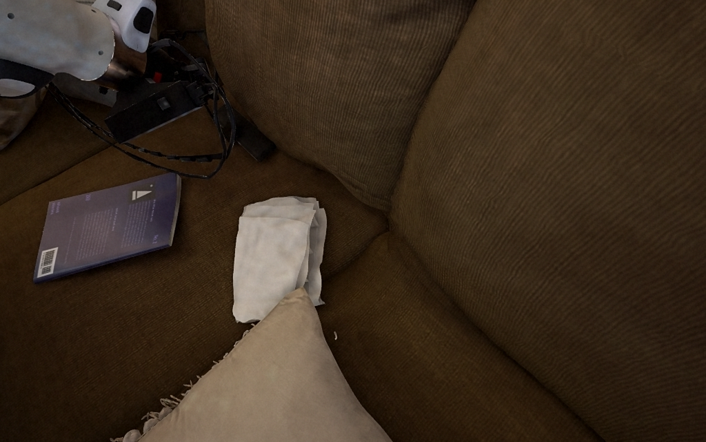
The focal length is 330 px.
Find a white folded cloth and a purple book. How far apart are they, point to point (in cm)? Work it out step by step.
White folded cloth: at (269, 242), depth: about 51.9 cm
Purple book: at (144, 207), depth: about 58.6 cm
Gap across the image: about 24.3 cm
Depth gap = 58.6 - 51.9 = 6.7 cm
Straight-line distance = sqrt(gap across the image^2 + depth gap^2) = sqrt(24.3^2 + 6.7^2) = 25.2 cm
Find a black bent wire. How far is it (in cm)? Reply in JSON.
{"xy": [163, 36], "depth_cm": 81.8}
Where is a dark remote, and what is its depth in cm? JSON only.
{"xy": [251, 135], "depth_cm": 66.0}
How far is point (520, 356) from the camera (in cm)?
40.0
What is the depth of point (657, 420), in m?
0.279
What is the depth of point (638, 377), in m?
0.266
